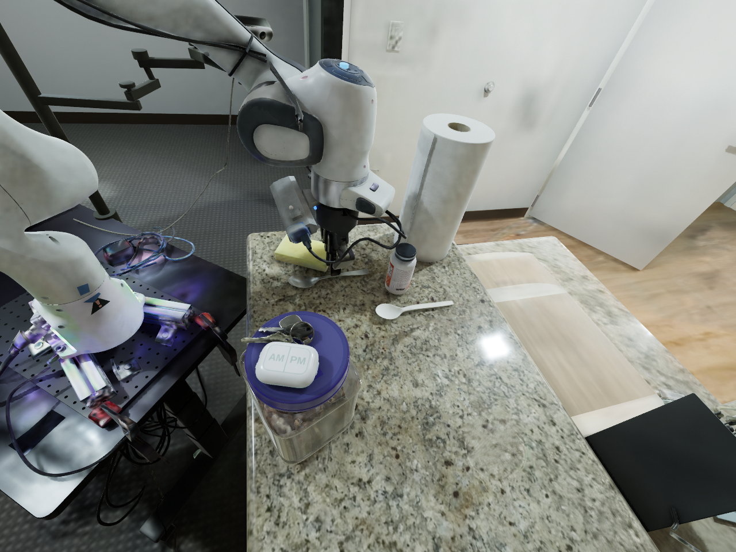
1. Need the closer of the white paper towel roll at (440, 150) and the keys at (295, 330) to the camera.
keys
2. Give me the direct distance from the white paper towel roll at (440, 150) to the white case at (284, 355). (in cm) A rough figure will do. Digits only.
43
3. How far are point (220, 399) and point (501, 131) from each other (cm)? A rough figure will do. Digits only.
223
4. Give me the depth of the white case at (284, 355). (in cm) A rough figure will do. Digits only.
32
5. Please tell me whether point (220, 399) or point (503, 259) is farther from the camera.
point (220, 399)
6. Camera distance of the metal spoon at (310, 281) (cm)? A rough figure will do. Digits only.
65
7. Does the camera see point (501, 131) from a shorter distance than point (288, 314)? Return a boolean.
false
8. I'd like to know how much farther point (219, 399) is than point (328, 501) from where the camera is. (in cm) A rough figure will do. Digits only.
100
